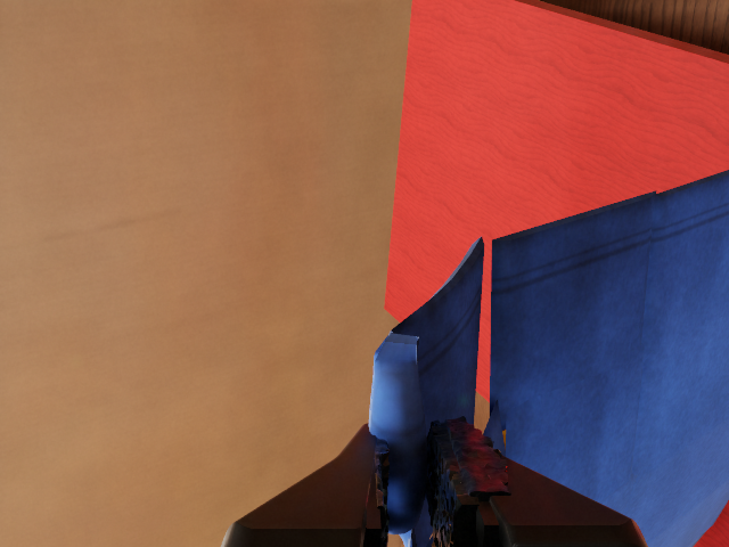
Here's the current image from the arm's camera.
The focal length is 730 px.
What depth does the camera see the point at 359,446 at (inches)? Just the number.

5.9

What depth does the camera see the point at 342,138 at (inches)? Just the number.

32.0

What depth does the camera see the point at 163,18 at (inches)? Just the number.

26.2

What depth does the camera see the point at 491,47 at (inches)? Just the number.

22.9

